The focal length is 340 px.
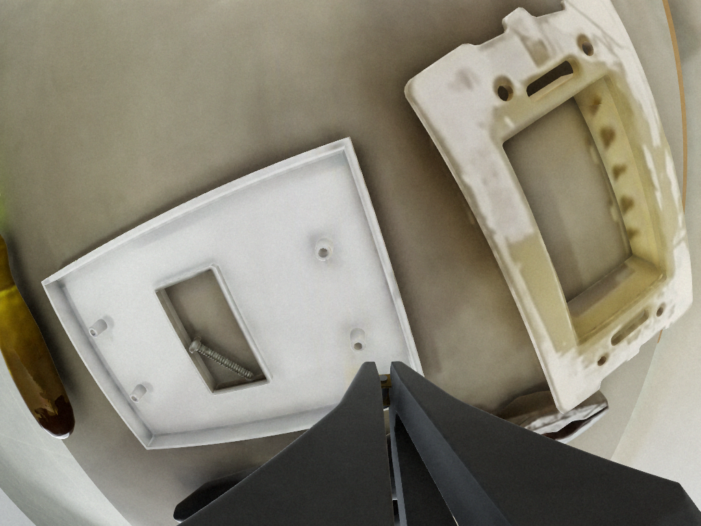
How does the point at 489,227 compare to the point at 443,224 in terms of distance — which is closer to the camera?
the point at 489,227

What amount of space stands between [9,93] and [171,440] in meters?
0.162

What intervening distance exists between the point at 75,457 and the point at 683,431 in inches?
13.97

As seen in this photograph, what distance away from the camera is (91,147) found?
8.7cm

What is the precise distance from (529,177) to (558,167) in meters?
0.012

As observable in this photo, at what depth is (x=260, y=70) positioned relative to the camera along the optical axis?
0.083m

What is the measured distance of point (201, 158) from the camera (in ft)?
0.296

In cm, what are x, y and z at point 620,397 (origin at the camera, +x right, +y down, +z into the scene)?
(13.6, 6.8, 12.5)

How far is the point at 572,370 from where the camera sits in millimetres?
92

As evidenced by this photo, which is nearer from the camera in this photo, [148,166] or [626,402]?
[148,166]

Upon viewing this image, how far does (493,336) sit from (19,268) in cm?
19.7

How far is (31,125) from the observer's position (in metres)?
0.082

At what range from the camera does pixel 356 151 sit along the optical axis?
91 millimetres

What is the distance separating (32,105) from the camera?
8.0cm

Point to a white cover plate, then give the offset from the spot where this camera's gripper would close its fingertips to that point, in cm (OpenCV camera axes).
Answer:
[326,237], offset (-1.5, -4.0, 0.5)

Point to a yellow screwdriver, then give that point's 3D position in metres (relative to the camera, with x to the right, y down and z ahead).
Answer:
[18, 325], at (-0.137, 0.026, 0.092)

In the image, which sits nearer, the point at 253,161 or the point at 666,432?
the point at 253,161

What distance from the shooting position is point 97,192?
92 millimetres

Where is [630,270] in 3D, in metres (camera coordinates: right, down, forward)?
(0.103, 0.003, 0.096)

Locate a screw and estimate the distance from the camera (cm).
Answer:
(233, 366), 10.9 cm
